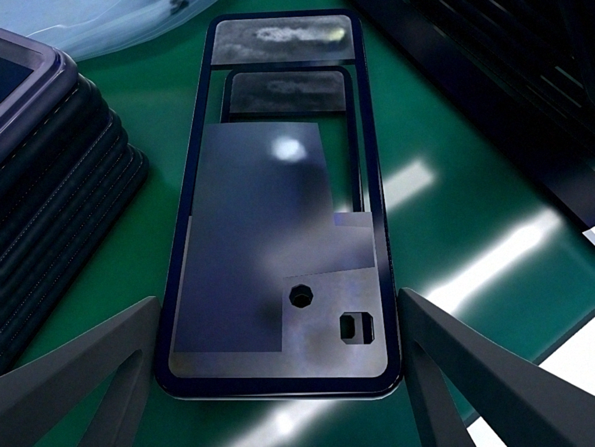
(1) nearer the camera? the black housing located at [238, 251] or the black stop bar located at [570, 191]
Solution: black housing
(2) What distance is there between the surface at [169, 138] and the black stop bar located at [570, 191]? (Unit: metres) Just the number.
Solution: 0.196
(3) Can you tell how far the surface at [304, 296] is from the camera? (Unit: metres) Just the number.
Solution: 0.132
(4) Range to the surface at [324, 198]? (Unit: metres) Just the number.
Solution: 0.104
(5) Distance of the surface at [313, 150] from camera < 0.2 meters? Return a boolean.
Solution: True
(6) I need to know: is the surface at [169, 138] nearer the camera than the surface at [451, 434] is? Return a boolean.
Solution: False
